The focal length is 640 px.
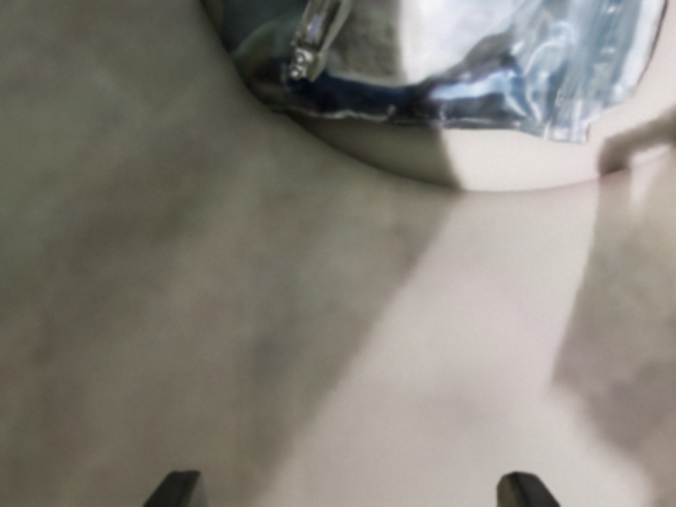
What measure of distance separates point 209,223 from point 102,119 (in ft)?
0.157

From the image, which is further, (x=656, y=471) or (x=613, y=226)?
(x=613, y=226)

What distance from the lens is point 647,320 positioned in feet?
0.686

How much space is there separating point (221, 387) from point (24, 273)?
6.1 centimetres

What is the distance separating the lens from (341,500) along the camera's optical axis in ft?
0.562

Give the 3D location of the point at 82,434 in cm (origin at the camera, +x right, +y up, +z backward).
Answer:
(-6.2, -4.4, -15.7)

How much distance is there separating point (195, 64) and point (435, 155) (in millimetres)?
110

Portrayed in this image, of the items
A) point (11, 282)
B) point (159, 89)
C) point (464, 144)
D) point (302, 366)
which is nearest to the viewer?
point (11, 282)

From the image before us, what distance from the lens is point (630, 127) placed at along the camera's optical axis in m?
0.266

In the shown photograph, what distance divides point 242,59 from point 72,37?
8.7 centimetres

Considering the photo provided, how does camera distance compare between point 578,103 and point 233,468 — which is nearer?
point 233,468

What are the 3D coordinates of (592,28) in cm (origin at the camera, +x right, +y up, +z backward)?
(9.5, 8.4, -24.1)

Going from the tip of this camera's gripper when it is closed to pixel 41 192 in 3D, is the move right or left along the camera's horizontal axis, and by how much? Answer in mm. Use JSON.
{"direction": "left", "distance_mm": 84}

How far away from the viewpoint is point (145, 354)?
18.0 cm

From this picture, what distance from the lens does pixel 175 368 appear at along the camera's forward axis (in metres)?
0.182

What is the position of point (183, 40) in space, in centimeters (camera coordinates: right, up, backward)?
(-6.1, 8.4, -25.4)

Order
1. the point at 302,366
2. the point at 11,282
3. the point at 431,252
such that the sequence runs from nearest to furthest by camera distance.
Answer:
the point at 11,282 < the point at 302,366 < the point at 431,252

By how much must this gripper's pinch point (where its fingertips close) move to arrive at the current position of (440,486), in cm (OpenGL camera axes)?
(2.6, -2.7, -7.8)

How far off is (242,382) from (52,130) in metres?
0.092

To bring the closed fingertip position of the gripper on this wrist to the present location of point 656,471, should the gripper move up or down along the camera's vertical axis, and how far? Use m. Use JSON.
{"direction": "down", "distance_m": 0.020}

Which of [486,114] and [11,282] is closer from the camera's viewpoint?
[11,282]

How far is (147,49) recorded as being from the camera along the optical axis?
0.765 ft

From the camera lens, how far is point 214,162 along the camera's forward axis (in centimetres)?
24.1

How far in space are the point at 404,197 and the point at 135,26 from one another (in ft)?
0.421

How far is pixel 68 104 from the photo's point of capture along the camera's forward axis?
195mm

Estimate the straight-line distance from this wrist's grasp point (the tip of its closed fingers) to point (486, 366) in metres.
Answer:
0.121

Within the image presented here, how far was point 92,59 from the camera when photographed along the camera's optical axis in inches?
8.17
